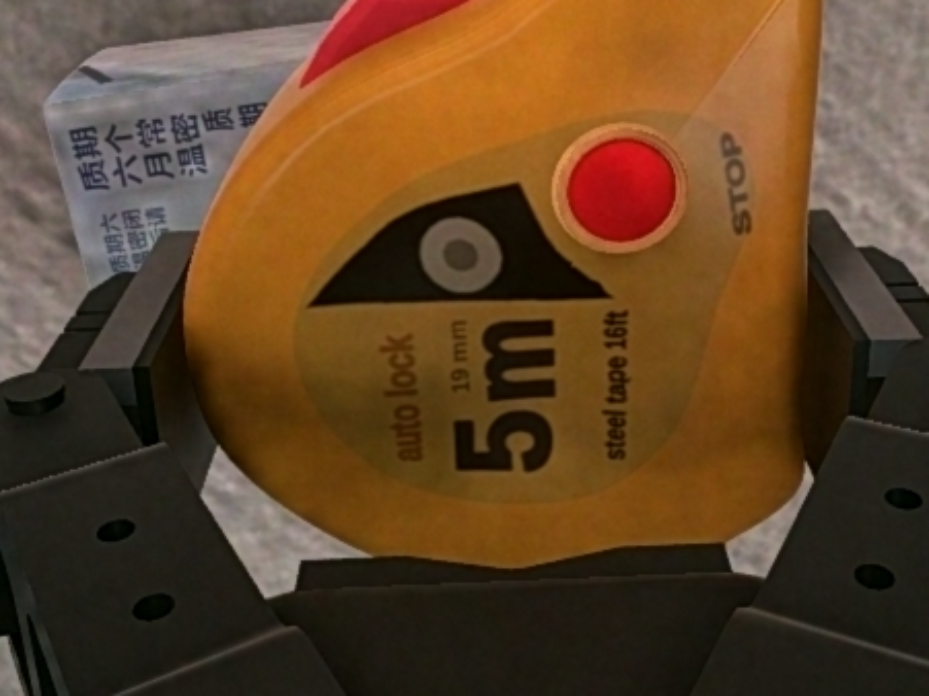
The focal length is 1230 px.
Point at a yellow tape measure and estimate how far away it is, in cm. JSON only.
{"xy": [546, 340], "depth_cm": 12.6}
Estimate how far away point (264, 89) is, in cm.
17.4
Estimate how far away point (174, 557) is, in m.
0.08
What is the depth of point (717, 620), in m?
0.08
